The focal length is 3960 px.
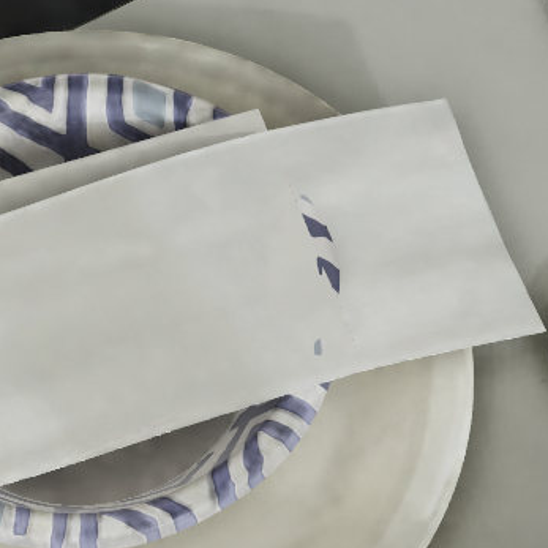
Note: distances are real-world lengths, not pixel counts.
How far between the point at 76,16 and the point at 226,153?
0.540 m

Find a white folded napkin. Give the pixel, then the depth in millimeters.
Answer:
[125,304], 1121 millimeters

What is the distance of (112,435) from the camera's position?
43.45 inches

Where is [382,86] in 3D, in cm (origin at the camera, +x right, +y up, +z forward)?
(3.3, 5.7, 120.3)

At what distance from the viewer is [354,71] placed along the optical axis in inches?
47.43

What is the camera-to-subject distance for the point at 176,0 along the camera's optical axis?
121.6cm

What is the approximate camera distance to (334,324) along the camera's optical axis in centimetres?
112.1

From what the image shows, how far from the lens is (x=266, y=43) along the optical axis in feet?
3.967

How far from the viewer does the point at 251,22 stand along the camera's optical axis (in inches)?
47.73

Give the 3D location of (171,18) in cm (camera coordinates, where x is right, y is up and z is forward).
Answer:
(-3.1, 7.8, 121.3)

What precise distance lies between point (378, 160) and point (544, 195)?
6.1 cm

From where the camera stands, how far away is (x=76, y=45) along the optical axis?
118.5cm

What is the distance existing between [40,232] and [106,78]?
0.056 m

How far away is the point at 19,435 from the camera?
110.4 cm

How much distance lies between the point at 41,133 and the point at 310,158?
0.262ft
